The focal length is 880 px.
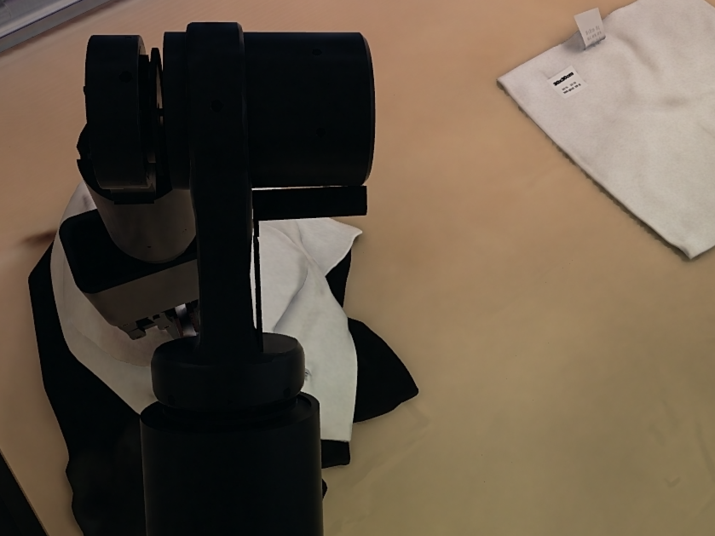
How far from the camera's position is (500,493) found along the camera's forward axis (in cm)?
77.6

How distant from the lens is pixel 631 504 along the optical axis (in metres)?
0.773

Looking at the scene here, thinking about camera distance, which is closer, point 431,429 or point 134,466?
point 134,466

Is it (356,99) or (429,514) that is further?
(429,514)

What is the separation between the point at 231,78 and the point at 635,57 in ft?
2.735

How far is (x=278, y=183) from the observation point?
0.338 m

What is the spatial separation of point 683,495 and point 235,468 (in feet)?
1.907

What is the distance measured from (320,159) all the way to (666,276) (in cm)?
65.4

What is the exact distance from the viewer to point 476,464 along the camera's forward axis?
2.588ft

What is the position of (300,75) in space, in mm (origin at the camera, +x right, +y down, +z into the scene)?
(-20, -69, 317)

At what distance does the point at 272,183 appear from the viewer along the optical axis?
33.7 cm

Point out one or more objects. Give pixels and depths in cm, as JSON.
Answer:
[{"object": "flat white towel", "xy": [675, 126], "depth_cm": 97.7}]

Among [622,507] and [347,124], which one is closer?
[347,124]

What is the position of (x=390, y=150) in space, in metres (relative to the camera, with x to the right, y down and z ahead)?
(0.036, -0.129, 0.961)

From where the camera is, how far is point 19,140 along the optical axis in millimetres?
958

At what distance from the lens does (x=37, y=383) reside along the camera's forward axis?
32.27 inches

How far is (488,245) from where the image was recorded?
0.903 metres

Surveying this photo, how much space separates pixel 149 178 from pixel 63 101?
2.325 ft
